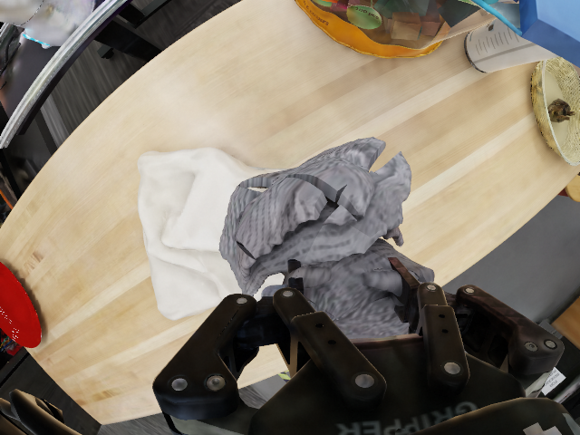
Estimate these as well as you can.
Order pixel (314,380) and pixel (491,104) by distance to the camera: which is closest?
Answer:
pixel (314,380)
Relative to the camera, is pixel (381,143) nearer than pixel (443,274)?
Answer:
yep
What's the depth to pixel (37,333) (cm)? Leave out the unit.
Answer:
47.4
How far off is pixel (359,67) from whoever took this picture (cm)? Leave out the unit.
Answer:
37.8
